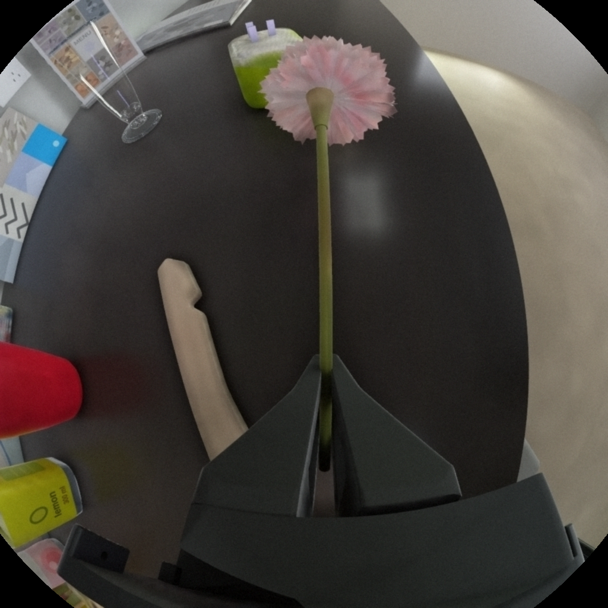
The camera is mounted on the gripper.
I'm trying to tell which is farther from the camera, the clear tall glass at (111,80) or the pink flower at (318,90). The clear tall glass.
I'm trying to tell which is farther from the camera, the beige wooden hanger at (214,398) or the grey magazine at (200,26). The grey magazine.
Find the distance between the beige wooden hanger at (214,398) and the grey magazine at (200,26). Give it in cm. 60.5 cm.
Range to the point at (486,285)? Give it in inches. 5.8 in.
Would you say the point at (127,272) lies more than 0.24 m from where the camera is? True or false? False.
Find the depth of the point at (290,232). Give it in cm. 16.7 cm.
